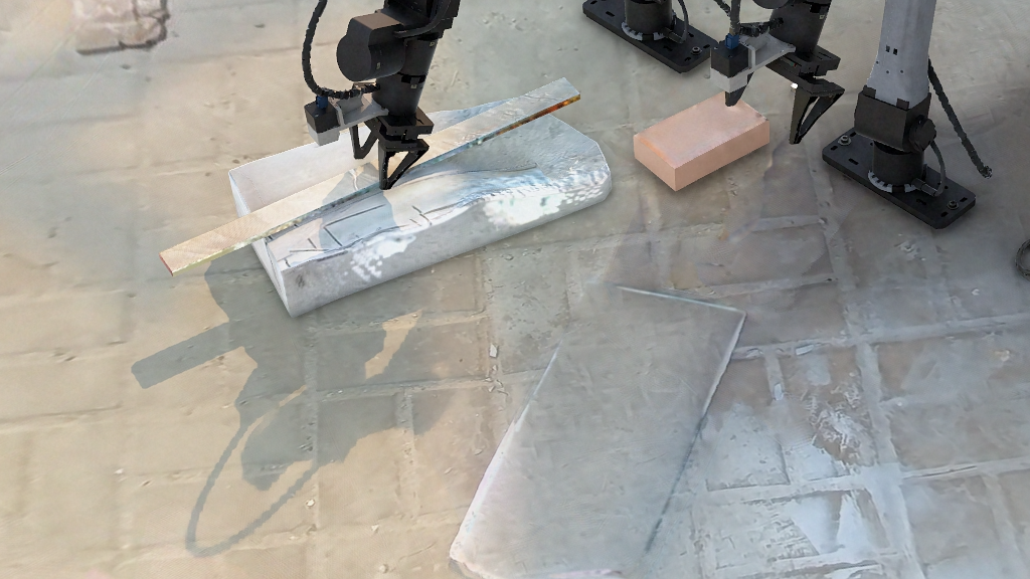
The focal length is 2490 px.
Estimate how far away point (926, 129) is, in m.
2.957
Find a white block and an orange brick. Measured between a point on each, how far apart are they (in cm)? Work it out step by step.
White block: pixel (427, 227), depth ≈ 299.9 cm
Orange brick: pixel (681, 139), depth ≈ 308.9 cm
Gap in the image plane ≈ 33.1 cm
Depth gap = 308.9 − 299.9 = 9.0 cm
Distance = √(gap in the image plane² + depth gap²) = √(33.1² + 9.0²) = 34.3 cm
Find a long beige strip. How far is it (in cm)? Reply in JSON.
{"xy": [294, 214], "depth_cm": 299.5}
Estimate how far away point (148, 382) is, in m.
2.937
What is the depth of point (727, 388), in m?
2.852
